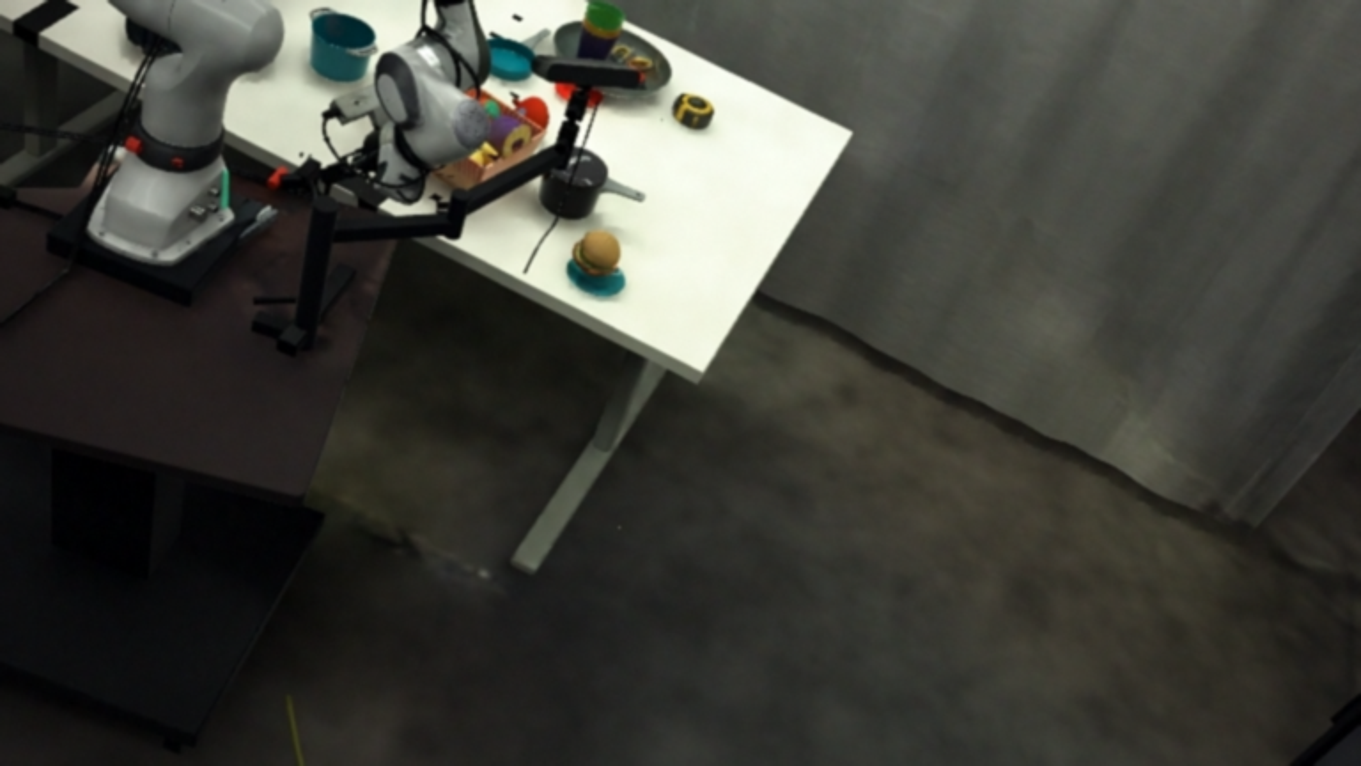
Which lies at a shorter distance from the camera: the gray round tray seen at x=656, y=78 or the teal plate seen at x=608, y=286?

the teal plate

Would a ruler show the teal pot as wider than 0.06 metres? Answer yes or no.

Yes.

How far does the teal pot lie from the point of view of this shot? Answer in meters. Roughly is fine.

The depth is 2.6 metres.

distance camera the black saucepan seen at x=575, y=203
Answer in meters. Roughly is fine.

About 2.5 metres from the camera.

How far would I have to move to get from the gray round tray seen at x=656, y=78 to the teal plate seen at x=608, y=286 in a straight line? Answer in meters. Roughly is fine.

I get 0.7 metres.

